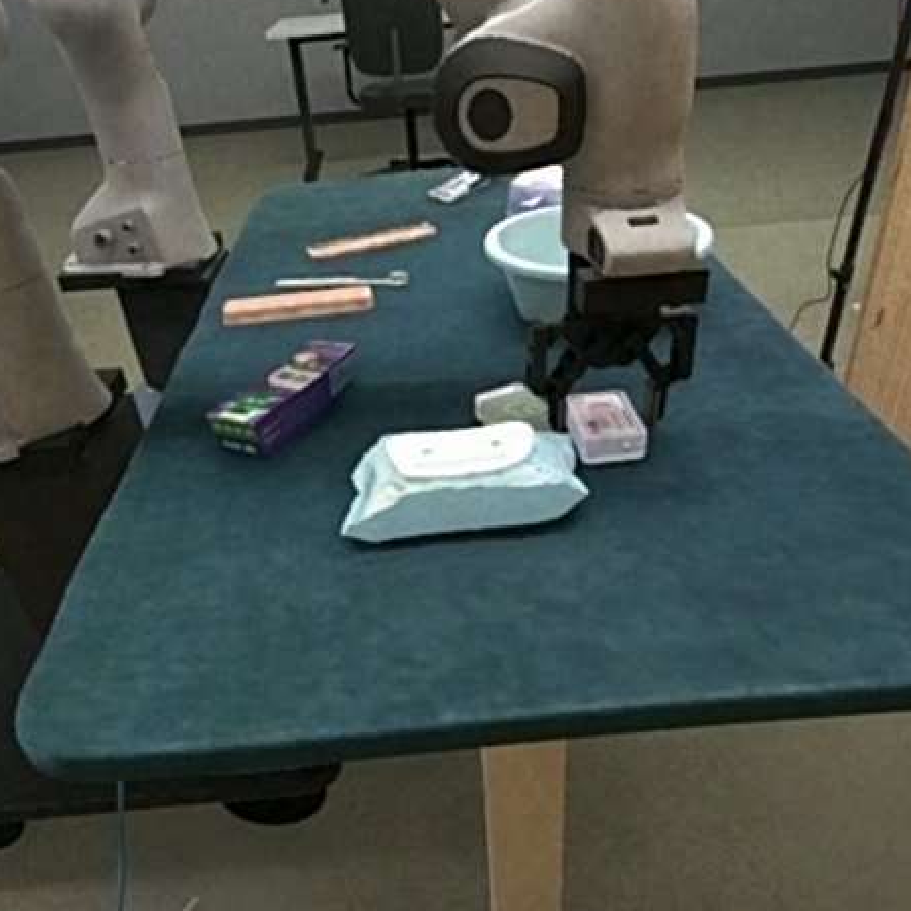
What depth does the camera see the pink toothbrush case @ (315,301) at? 103.2 cm
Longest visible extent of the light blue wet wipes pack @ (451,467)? 17.5 cm
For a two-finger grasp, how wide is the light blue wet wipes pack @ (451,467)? 8.1 cm
